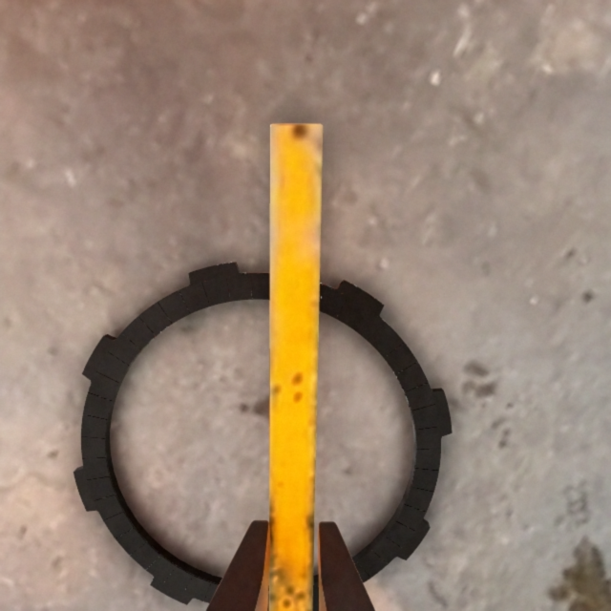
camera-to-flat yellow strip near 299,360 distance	0.10 m
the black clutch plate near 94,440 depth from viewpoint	0.14 m
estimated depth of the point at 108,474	0.14 m
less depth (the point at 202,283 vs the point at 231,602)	The point at 231,602
